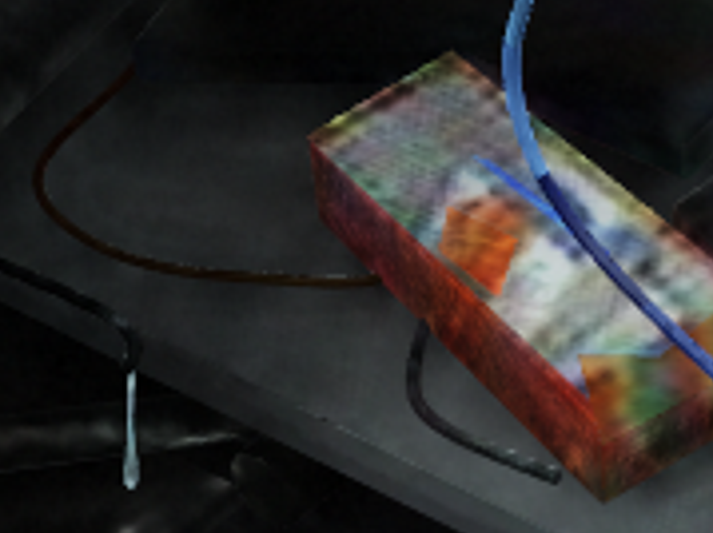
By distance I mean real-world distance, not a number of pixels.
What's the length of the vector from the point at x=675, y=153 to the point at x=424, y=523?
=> Somewhere around 0.9 feet.
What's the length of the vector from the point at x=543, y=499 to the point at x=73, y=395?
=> Somewhere around 1.5 feet.
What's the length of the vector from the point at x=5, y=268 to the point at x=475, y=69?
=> Somewhere around 1.6 feet.
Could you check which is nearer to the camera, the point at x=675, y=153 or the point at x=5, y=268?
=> That would be the point at x=5, y=268.
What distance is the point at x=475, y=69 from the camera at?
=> Depth: 7.0 feet.
